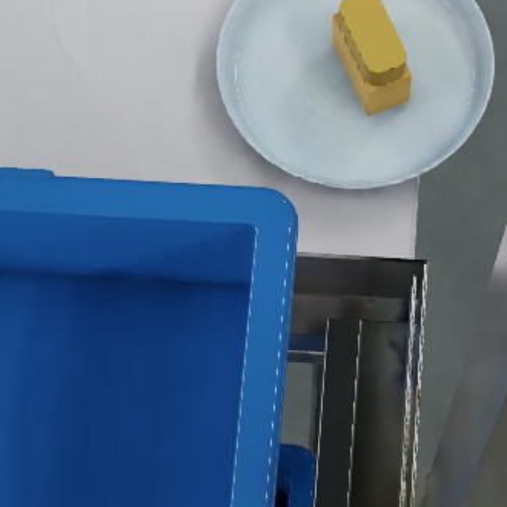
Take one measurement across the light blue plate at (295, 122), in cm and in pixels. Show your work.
Physical size ≈ 18.5 cm
Opposite edges: (217, 63), (494, 63)
Size in the image = 494 - 217 = 277 px
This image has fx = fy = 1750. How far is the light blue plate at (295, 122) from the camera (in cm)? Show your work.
Distance = focal length × physical size / size in the image = 1750 × 18.5 / 277 = 116.9 cm
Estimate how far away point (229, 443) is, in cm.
95.1
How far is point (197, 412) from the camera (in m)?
0.956
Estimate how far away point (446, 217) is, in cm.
193.9
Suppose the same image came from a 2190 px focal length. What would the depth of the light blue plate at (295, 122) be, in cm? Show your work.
Distance = focal length × physical size / size in the image = 2190 × 18.5 / 277 = 146.3 cm
